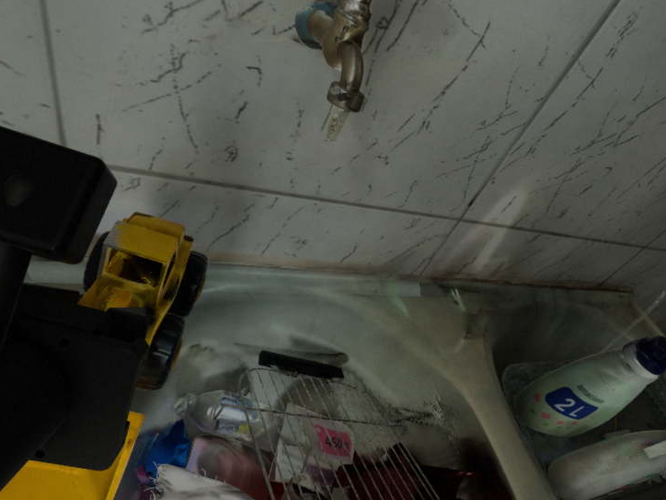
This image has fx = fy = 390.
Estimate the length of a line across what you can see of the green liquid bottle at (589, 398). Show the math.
Actual size ≈ 10.7 cm
Opposite edges: (571, 362), (602, 423)
Size in the image = √((602 − 571)² + (423 − 362)²) = 68 px
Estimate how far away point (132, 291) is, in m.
0.274
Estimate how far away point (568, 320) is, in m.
0.816
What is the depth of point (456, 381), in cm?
55.6
